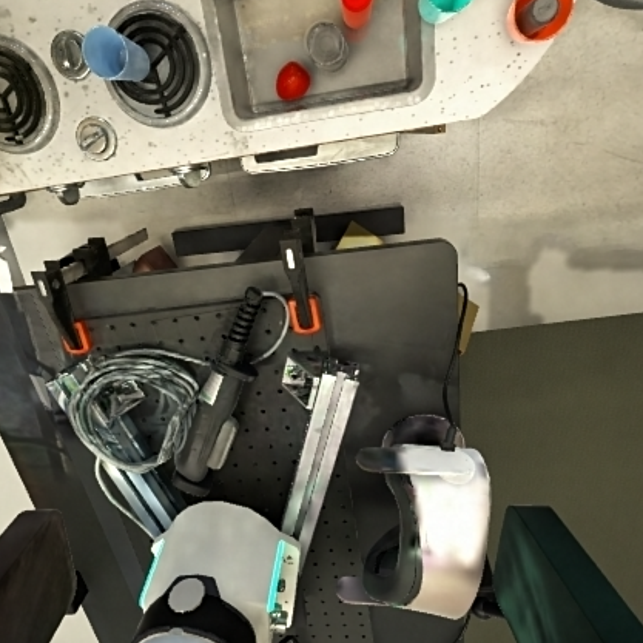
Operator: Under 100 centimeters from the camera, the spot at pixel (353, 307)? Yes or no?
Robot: Yes
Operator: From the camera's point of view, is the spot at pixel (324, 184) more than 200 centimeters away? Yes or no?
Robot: No
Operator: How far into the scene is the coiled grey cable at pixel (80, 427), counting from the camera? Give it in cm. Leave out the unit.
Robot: 48.6
